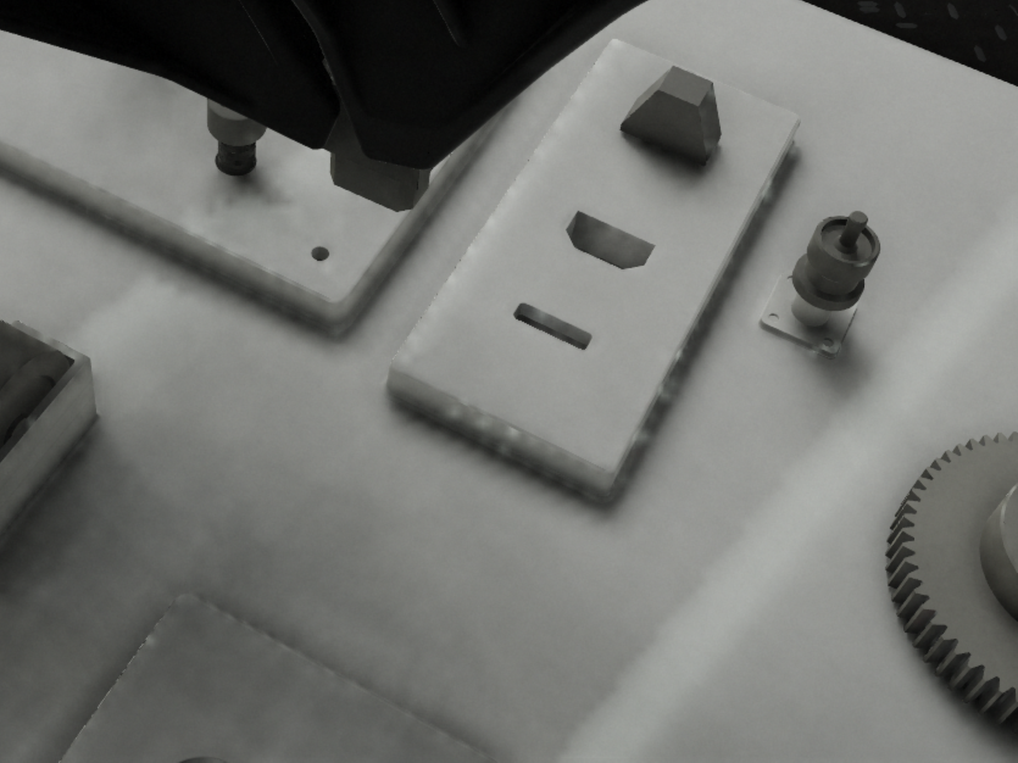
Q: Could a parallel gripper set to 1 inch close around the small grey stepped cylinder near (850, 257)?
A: yes
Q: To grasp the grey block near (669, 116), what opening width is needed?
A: 0.8 inches
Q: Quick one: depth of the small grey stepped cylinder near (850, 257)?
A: The small grey stepped cylinder near (850, 257) sits about 12.4 inches away.
